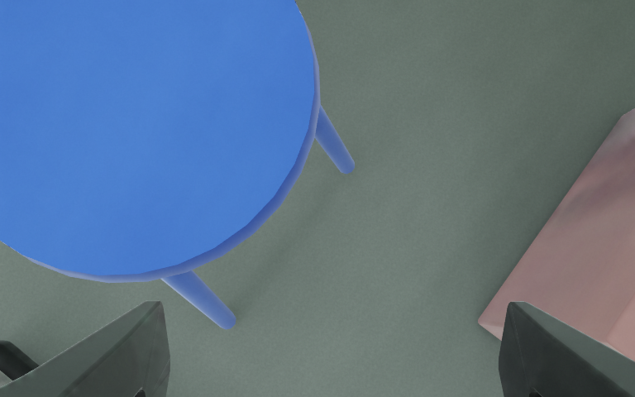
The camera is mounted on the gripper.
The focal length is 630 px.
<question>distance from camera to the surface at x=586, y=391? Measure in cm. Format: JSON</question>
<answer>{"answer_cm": 7.4}</answer>
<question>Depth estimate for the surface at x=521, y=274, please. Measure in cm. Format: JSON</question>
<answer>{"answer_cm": 84.0}</answer>
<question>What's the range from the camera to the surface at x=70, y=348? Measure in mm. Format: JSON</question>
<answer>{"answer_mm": 79}</answer>
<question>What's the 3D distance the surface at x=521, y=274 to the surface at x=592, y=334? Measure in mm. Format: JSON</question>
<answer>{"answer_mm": 324}</answer>
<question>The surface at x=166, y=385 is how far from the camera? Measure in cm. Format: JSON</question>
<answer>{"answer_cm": 10.6}</answer>
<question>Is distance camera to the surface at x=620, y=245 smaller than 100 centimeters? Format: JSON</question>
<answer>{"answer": true}</answer>
